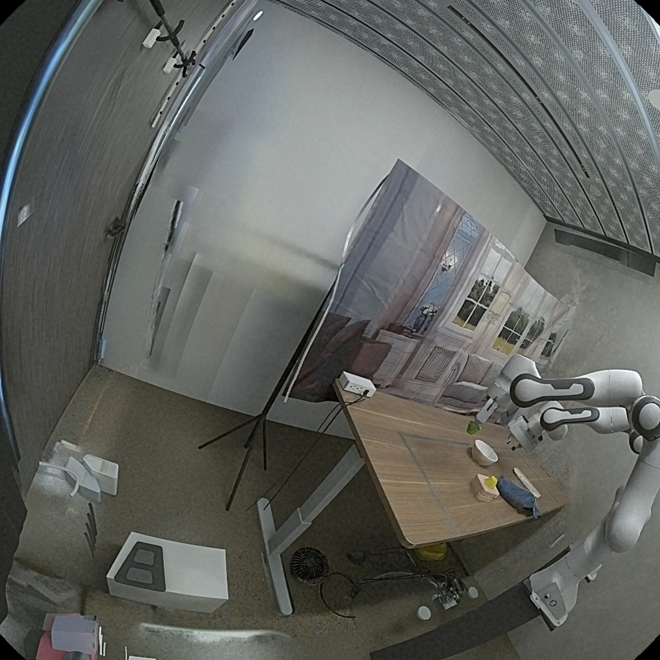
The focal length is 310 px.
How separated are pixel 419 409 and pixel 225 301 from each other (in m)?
1.198

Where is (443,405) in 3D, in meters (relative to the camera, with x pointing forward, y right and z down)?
(1.547, 0.609, 0.402)

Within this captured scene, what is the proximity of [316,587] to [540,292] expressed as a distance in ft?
6.057

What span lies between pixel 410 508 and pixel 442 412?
86.0cm

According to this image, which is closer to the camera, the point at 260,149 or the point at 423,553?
the point at 260,149

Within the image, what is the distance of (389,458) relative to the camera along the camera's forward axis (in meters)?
0.933

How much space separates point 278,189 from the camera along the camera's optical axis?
4.949ft

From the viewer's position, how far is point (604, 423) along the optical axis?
81.3cm

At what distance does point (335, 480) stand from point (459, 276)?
910 millimetres

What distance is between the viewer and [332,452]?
2.181m

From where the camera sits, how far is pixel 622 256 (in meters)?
1.317

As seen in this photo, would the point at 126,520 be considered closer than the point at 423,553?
Yes

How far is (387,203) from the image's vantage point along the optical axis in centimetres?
93.7

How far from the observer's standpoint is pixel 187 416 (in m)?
1.740

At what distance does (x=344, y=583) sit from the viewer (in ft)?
3.977

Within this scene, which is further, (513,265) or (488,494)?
(513,265)

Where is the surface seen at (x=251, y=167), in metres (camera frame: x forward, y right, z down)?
(1.419, -0.406, -0.845)
